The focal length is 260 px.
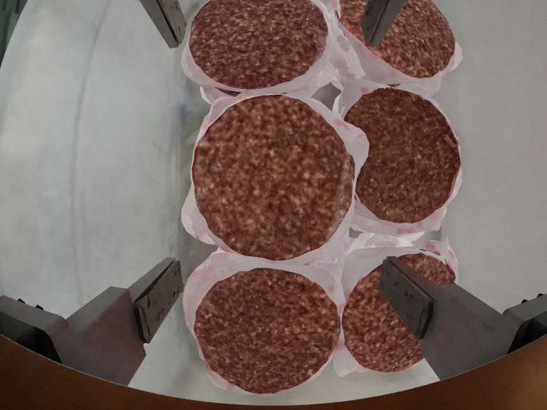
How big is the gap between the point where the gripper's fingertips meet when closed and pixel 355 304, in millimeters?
121

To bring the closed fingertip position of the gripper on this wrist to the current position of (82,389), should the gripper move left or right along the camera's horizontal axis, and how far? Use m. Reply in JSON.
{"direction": "left", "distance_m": 0.027}

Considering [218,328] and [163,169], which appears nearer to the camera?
[218,328]

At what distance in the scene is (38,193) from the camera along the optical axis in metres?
0.083

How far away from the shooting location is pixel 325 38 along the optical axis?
0.638ft

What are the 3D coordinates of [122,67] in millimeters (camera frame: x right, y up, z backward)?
(-99, 90, -136)

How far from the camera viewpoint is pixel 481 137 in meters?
0.177

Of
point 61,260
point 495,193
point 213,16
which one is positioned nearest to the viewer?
point 61,260

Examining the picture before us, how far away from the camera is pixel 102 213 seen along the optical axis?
0.427 ft

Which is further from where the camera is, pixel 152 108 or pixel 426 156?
pixel 426 156

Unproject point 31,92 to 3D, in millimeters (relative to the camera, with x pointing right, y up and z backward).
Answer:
(-105, 49, -71)

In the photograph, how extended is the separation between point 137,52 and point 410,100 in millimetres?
228

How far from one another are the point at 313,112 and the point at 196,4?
20.0cm

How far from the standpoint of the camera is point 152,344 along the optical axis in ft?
0.565

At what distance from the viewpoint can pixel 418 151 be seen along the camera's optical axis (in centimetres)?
20.1

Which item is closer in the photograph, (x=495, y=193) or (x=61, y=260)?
(x=61, y=260)

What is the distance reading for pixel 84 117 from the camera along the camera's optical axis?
110 mm

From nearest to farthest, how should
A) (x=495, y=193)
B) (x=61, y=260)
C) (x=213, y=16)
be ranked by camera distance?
(x=61, y=260)
(x=495, y=193)
(x=213, y=16)

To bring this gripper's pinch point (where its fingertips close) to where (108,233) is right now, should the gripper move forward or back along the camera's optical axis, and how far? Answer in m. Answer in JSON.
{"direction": "forward", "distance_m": 0.031}

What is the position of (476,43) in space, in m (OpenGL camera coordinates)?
(0.187, 0.150, -0.158)

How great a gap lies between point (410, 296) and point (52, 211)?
15.2 cm

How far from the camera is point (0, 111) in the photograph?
0.190ft

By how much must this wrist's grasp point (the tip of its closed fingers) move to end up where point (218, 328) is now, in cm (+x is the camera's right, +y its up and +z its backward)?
(-4.7, -6.6, -8.1)

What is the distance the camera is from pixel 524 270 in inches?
5.08

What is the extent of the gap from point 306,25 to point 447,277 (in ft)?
0.846

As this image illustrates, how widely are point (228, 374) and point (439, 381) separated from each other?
0.696ft
